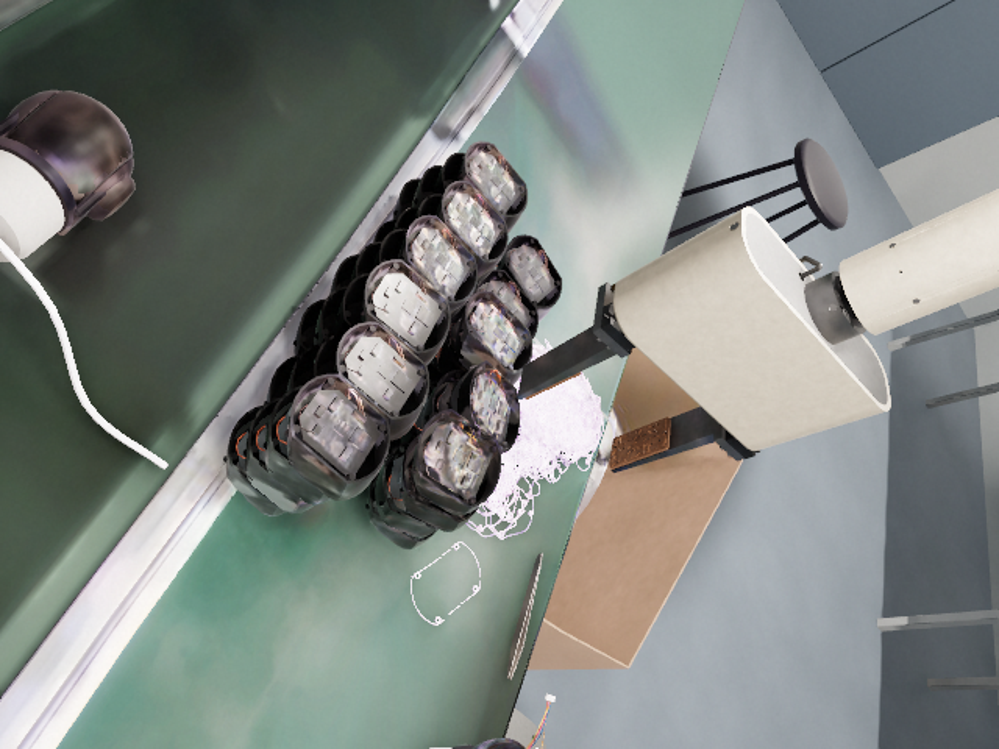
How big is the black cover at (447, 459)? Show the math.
Physical size ≈ 7.5 cm
Endpoints: (418, 440), (494, 490)
Size in pixels = √((494 - 418)² + (490 - 440)²) = 91 px
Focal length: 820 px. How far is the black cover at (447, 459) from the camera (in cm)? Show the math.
Distance from the camera = focal length × physical size / size in pixels = 820 × 7.5 / 91 = 67.6 cm
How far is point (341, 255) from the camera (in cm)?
79.9
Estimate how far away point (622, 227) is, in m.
1.199
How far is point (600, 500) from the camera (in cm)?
206.2
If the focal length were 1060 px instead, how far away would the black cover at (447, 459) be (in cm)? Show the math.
Distance from the camera = focal length × physical size / size in pixels = 1060 × 7.5 / 91 = 87.4 cm
